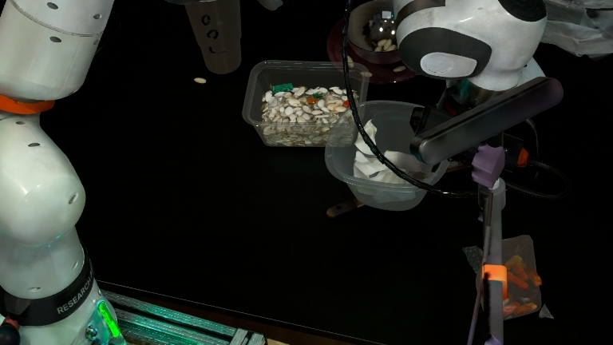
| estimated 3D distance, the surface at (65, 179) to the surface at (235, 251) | 0.6 m |
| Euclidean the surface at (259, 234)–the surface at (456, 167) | 0.3 m |
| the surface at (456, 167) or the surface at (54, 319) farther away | the surface at (456, 167) |
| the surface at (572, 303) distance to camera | 2.1 m |
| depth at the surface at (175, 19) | 2.6 m |
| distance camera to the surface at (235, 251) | 2.2 m |
